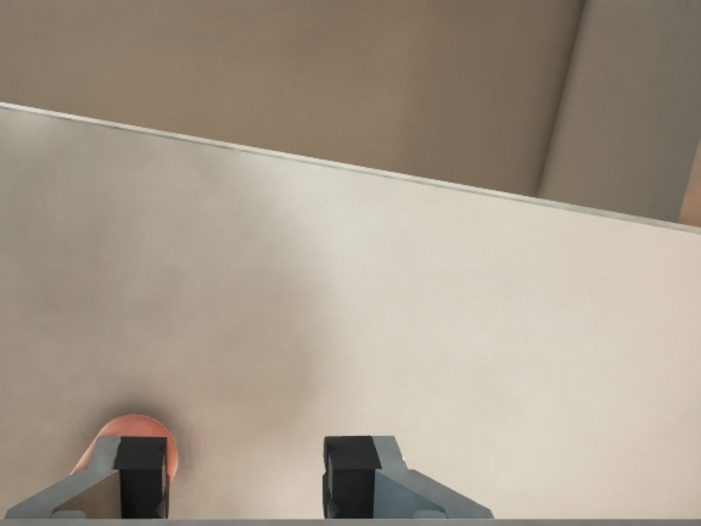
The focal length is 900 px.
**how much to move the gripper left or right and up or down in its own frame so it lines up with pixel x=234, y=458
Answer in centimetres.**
Shift 0.2 cm to the left and 5.2 cm down.

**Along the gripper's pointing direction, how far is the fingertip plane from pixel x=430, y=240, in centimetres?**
Roughly 10.3 cm.

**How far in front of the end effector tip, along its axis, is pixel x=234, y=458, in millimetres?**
That'd be 100 mm.

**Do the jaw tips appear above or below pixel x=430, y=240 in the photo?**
In the photo, the jaw tips are below pixel x=430, y=240.

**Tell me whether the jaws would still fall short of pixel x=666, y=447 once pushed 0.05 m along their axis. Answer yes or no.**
Yes

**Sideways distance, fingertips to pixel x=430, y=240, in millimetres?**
60 mm to the right, roughly.

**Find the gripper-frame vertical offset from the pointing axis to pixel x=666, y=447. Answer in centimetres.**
The gripper should go 4.1 cm down.

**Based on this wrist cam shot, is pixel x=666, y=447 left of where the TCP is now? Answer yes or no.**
No

